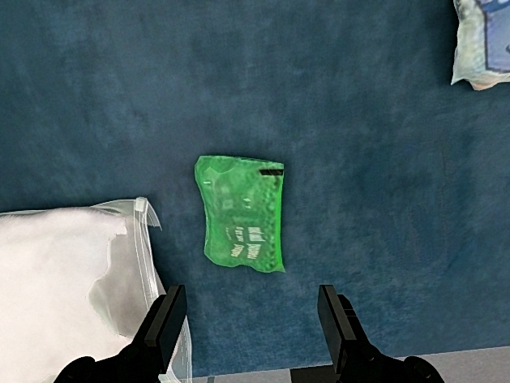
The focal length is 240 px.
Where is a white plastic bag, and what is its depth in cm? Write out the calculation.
Pixel: (127, 292)
Edges: (120, 334), (127, 199)
Span in pixels = √((127 − 120)² + (334 − 199)²) = 135 px
Physical span ≈ 10.1 cm
Distance = focal length × physical span / span in pixels = 240 × 10.1 / 135 = 18.0 cm
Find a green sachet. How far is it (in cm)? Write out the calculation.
Pixel: (234, 238)
Edges: (205, 214), (280, 213)
Span in pixels = √((280 − 205)² + (214 − 213)²) = 75 px
Physical span ≈ 5.8 cm
Distance = focal length × physical span / span in pixels = 240 × 5.8 / 75 = 18.6 cm
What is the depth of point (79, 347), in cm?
20.4
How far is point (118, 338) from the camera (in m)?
0.184
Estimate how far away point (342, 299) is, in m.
0.130
